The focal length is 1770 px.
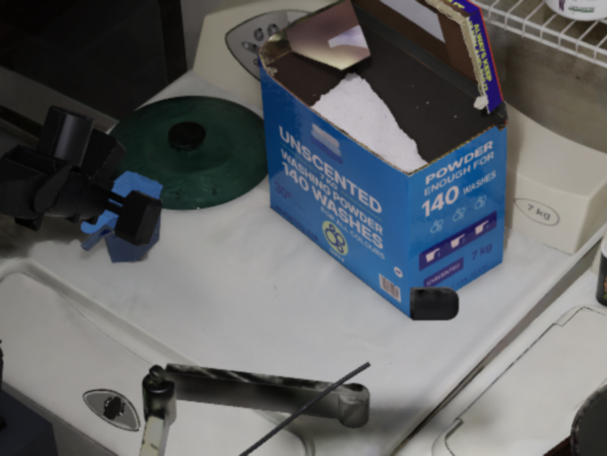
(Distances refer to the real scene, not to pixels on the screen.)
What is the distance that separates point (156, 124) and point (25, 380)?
0.443 m

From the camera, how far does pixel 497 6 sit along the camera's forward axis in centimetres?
265.3

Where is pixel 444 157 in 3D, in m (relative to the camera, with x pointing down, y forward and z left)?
(-0.083, 2.100, -0.168)

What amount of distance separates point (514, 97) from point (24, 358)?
0.900 m

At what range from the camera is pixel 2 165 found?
2.070m

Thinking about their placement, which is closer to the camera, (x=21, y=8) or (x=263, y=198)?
(x=263, y=198)

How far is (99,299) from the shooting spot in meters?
2.304

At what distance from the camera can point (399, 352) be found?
2.203 metres

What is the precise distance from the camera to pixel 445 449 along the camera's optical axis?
206.4cm

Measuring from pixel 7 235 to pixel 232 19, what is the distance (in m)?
0.468

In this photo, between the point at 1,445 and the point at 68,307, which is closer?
the point at 1,445

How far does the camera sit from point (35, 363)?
2.291 metres

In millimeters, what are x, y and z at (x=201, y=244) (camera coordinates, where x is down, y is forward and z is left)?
(22, 2360, 137)

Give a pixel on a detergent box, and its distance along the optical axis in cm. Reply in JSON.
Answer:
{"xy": [427, 143], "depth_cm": 231.4}

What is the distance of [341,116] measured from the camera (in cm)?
236.1

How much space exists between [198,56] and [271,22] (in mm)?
150

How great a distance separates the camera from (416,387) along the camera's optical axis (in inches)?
85.02

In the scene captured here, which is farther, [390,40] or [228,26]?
[228,26]
